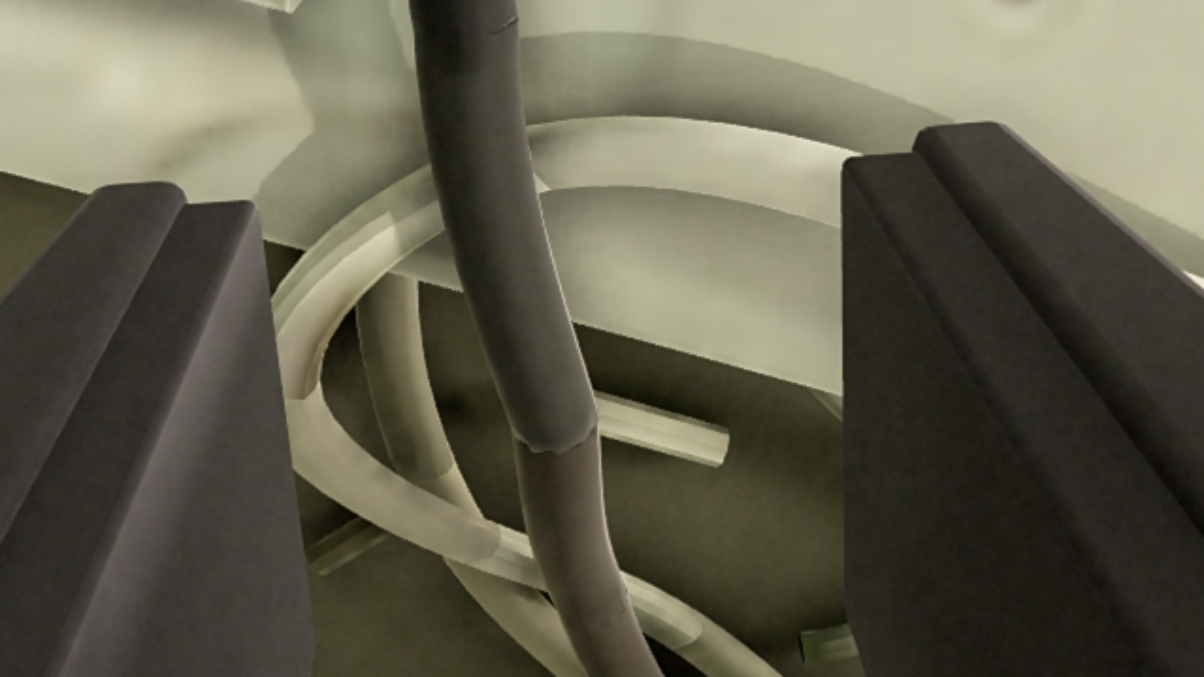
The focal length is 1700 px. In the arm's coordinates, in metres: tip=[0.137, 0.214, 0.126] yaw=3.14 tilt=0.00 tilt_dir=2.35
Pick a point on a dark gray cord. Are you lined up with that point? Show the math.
Dark gray cord: at (594, 615)
Going straight down, the gripper lands at: (545, 149)
Error right in the picture ~ 0.001 m
Error up in the picture ~ -0.047 m
Picture right, in the arm's axes = (cos(yaw), sin(yaw)) = (cos(3.14), sin(3.14)) = (-1.000, 0.002)
Picture up, in the arm's axes = (-sin(yaw), cos(yaw)) = (-0.002, -1.000)
Move = error right * picture right + error up * picture up = 0.001 * (-1.000, 0.002) + (-0.047) * (-0.002, -1.000) = (-0.001, 0.047) m
Target = tip + move = (0.137, 0.214) + (-0.001, 0.047) = (0.136, 0.261) m
Length of the move = sqrt((-0.001)**2 + 0.047**2) = 0.047 m
Lined up (within 0.02 m)? 0.047 >= 0.02, so no
